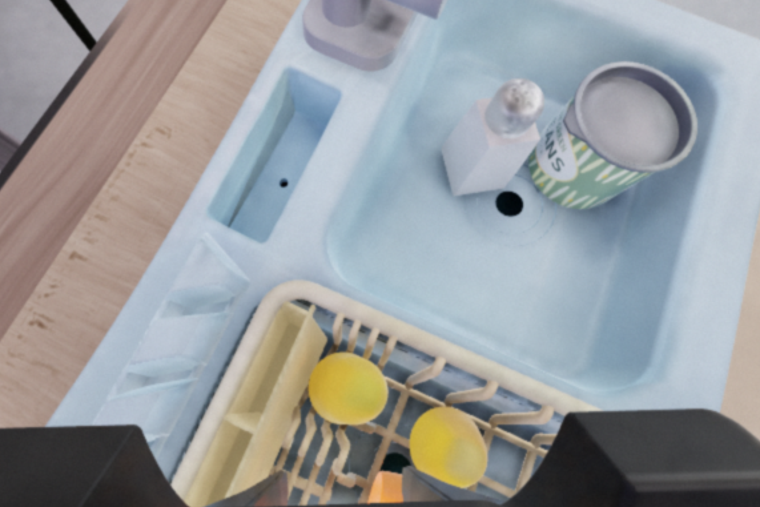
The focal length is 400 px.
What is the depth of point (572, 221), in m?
0.259
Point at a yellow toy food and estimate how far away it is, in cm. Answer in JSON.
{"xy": [334, 378], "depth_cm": 17.5}
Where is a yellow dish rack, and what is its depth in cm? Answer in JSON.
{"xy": [269, 415], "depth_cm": 17.1}
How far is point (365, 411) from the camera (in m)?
0.163
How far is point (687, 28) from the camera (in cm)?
23.1
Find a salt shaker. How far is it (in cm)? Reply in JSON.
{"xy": [489, 136], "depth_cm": 20.7}
